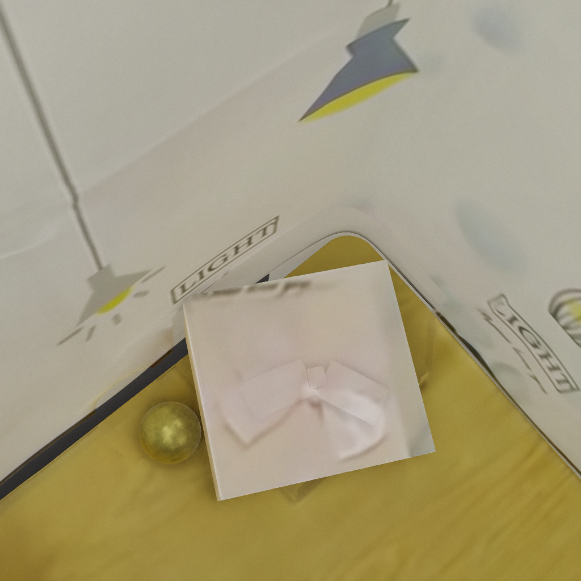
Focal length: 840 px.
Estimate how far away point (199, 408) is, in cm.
69.4
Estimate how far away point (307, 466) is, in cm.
61.4
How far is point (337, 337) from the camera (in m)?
0.64
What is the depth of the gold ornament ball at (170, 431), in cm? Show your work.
Real size ~ 4.8 cm
Edge pixels: (170, 401), (170, 463)
Size in pixels = 463 - 401 = 62 px
Depth = focal length * real size / size in pixels = 840 * 4.8 / 62 = 65.0 cm
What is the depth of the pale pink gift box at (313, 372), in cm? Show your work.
Real size ~ 16.6 cm
Edge pixels: (197, 399), (410, 351)
Size in pixels = sqrt((410 - 197)**2 + (399 - 351)**2) = 218 px
Depth = focal length * real size / size in pixels = 840 * 16.6 / 218 = 64.0 cm
